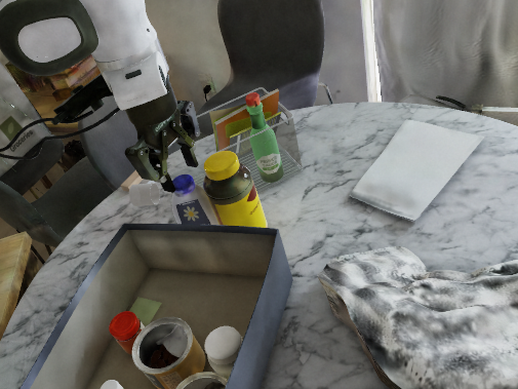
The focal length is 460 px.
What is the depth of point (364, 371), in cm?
59.9
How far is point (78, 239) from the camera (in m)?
0.946
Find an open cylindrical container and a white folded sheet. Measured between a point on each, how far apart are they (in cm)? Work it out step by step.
Open cylindrical container: pixel (174, 355), depth ≈ 65.1 cm
White folded sheet: pixel (439, 156), depth ≈ 82.5 cm
Offset across the image ≈ 54.4 cm
Depth offset = 82.5 - 65.1 = 17.4 cm
Total distance = √(offset across the image² + depth offset²) = √(54.4² + 17.4²) = 57.1 cm
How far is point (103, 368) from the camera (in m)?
0.704
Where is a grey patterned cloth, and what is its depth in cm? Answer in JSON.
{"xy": [488, 331], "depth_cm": 55.6}
